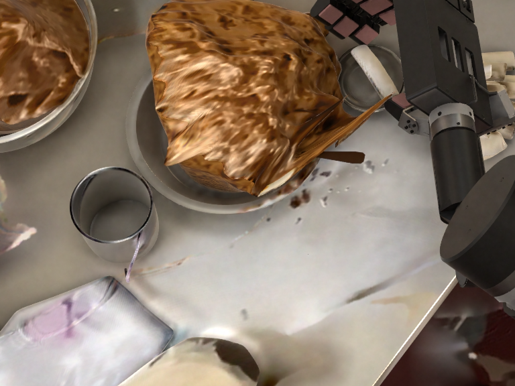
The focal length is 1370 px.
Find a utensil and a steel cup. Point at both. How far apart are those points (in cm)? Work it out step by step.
Utensil: at (354, 157), depth: about 147.9 cm
Steel cup: at (121, 208), depth: about 154.7 cm
Gap across the image: about 27.0 cm
Depth gap = 154.7 - 147.9 = 6.8 cm
Distance = sqrt(gap across the image^2 + depth gap^2) = sqrt(27.0^2 + 6.8^2) = 27.8 cm
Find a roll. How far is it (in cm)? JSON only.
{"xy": [371, 70], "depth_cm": 155.6}
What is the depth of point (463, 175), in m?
1.329
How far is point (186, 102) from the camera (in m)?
1.478
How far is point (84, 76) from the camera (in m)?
1.521
